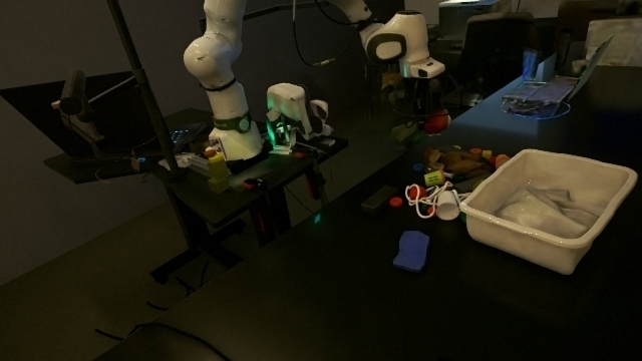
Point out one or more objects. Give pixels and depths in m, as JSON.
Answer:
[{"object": "laptop", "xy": [533, 57], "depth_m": 1.820}, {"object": "brown plush toy", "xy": [452, 161], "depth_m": 1.221}, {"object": "white plastic bin", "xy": [532, 245], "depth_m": 0.832}]

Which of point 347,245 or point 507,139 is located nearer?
point 347,245

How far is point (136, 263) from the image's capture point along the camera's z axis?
2.354 m

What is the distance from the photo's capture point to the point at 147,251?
2.445 m

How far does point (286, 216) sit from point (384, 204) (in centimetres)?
42.1

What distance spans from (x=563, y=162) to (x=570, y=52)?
1460 millimetres

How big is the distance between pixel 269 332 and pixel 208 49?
0.745 m

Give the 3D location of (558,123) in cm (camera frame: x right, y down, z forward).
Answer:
(85.5, -20.4, 144.0)

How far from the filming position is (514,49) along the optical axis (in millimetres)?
2234

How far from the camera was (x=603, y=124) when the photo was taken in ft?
4.523

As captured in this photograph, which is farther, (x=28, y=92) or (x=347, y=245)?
(x=28, y=92)

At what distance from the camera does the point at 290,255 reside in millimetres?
1032

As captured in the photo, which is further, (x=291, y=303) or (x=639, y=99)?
(x=639, y=99)

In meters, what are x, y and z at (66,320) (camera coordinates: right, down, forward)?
(-1.288, 0.709, 2.024)

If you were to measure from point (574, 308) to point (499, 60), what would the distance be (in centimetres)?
187.6

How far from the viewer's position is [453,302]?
81.7 cm

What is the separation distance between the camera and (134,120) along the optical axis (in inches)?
59.08

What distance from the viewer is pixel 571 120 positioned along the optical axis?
1444 mm
